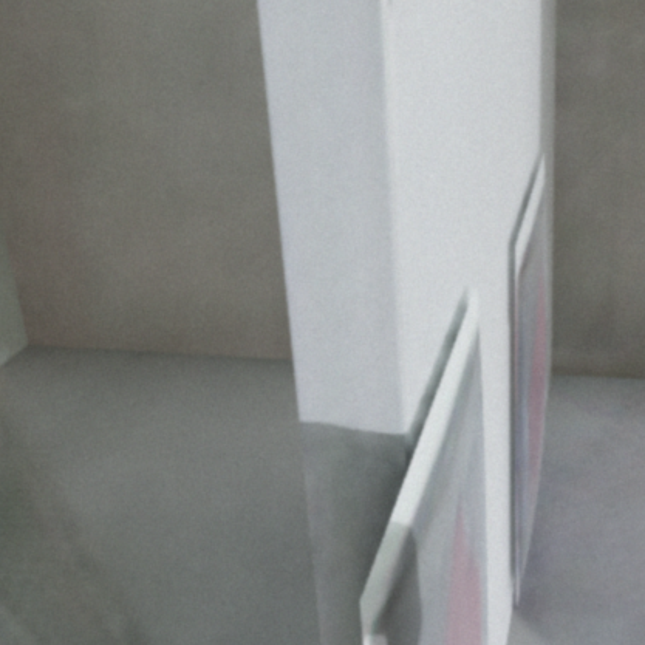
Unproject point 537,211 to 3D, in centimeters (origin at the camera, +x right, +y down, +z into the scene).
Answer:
(6.1, -3.1, 27.7)

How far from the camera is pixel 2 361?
476 millimetres

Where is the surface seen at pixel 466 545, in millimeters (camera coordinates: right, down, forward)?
(23, 35, 157)

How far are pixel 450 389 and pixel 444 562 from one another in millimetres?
25

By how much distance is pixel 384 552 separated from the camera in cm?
11.2

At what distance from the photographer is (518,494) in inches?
10.53

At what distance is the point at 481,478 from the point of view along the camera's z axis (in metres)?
0.176

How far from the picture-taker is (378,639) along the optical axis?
0.109 m

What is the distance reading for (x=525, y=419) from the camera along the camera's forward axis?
264 millimetres

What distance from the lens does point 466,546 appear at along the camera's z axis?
0.514ft

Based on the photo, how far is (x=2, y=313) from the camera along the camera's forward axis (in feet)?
1.555

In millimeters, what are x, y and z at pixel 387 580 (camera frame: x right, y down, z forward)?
(7, 29, 111)

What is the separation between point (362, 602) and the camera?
0.341 feet

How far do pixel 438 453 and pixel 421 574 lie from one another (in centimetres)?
1.8
